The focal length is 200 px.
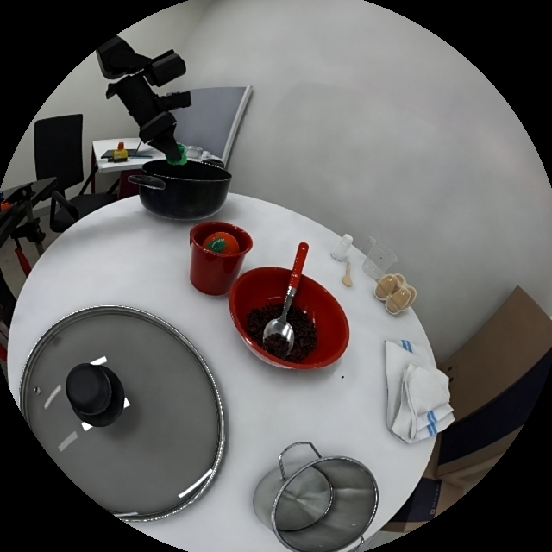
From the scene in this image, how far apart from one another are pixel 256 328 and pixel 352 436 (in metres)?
0.193

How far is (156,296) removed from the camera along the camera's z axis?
0.809 ft

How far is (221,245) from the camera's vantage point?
27.3cm

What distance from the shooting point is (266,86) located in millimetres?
792

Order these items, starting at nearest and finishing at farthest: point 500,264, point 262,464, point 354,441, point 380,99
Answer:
1. point 262,464
2. point 354,441
3. point 500,264
4. point 380,99

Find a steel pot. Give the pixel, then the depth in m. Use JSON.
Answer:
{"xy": [286, 498], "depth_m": 0.106}

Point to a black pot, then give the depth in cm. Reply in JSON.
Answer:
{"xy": [191, 189], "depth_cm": 36.1}

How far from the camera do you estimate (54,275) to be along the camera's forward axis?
0.176 meters

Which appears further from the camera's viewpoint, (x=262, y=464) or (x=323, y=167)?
(x=323, y=167)

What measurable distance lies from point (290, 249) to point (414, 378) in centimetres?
38.8

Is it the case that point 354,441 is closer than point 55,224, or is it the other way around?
point 354,441

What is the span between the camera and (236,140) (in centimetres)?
104.7

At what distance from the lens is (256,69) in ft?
2.514

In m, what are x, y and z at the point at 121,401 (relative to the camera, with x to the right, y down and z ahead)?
(-0.130, 0.106, 0.108)

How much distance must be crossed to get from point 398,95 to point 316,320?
3.134 feet

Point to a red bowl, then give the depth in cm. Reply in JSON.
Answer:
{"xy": [335, 323], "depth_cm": 27.0}

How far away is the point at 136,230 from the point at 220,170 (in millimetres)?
309

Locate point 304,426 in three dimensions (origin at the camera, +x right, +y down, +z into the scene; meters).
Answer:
(0.033, 0.171, 0.180)

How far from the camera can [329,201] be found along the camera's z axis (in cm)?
85.3

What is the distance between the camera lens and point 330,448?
16.2 cm
